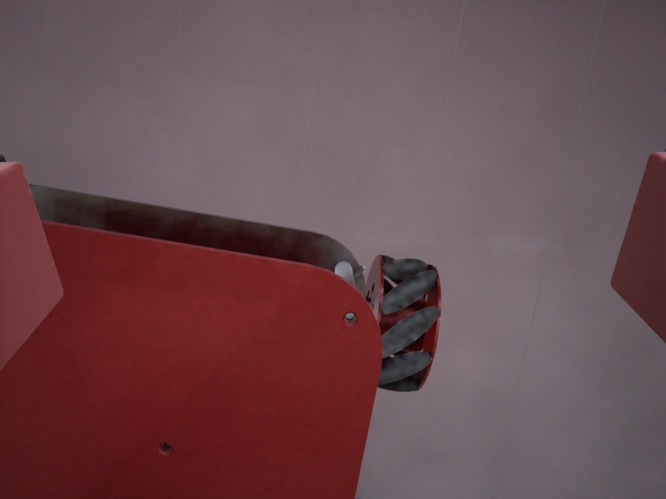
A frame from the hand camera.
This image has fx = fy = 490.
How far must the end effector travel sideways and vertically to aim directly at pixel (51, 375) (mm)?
left by 234; down by 255
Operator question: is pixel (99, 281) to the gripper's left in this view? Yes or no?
Yes
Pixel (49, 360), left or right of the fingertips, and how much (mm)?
left by 234
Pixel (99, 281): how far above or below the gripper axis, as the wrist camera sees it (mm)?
down by 177
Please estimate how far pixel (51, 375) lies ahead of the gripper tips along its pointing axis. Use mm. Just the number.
244
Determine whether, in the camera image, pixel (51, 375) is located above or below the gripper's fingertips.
Below
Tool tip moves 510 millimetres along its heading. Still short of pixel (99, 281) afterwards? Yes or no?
No
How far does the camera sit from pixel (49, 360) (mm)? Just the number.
406
